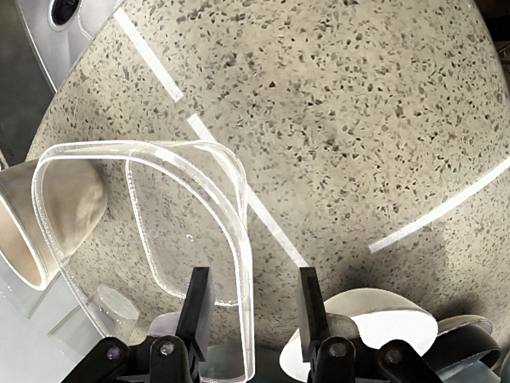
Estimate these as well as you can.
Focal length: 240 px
Relative to the fingertips, the closer of pixel <439, 243> and pixel <246, 76> is pixel <246, 76>.
Distance from the fingertips to pixel <433, 220>: 14.6 centimetres.
